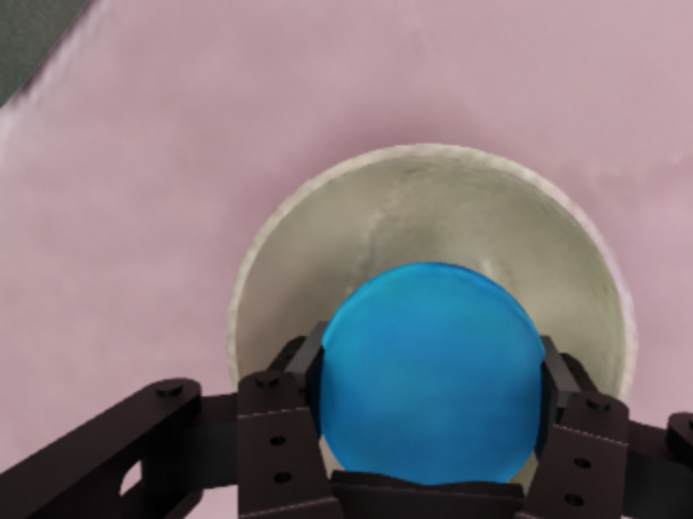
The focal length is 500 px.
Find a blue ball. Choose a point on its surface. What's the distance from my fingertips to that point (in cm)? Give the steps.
Where the fingertips would meet: at (431, 365), depth ≈ 14.8 cm
Blue ball: at (435, 346), depth ≈ 11.3 cm
Forward = object depth − fingertip depth = 11.3 − 14.8 = -3.5 cm
Right of the fingertips ≈ 0.0 cm
Down from the fingertips ≈ -1.4 cm
Distance = √(forward² + right² + down²) = √((-3.5)² + 0.0² + (-1.4)²) = 3.8 cm
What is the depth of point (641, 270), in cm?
19.3
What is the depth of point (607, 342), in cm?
15.3
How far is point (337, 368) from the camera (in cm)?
12.0
